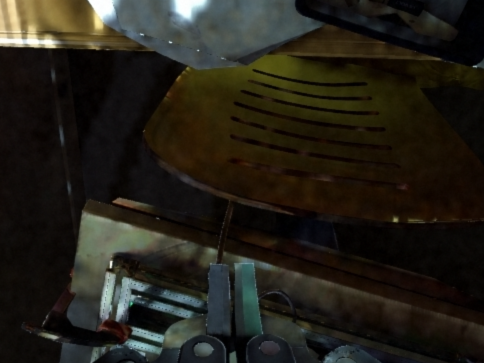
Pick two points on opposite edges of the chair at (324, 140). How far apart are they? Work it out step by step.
Physical size ≈ 40.3 cm
Edges: (151, 117), (480, 161)
Size in the image = sqrt((480 - 151)^2 + (161 - 117)^2) = 332 px
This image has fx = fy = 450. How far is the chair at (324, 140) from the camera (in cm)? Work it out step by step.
Distance = focal length * physical size / size in the image = 450 * 40.3 / 332 = 54.6 cm
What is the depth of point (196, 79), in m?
0.60
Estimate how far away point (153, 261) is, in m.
0.59
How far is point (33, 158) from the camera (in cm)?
116.2
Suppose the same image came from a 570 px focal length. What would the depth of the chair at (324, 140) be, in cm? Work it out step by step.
Distance = focal length * physical size / size in the image = 570 * 40.3 / 332 = 69.2 cm
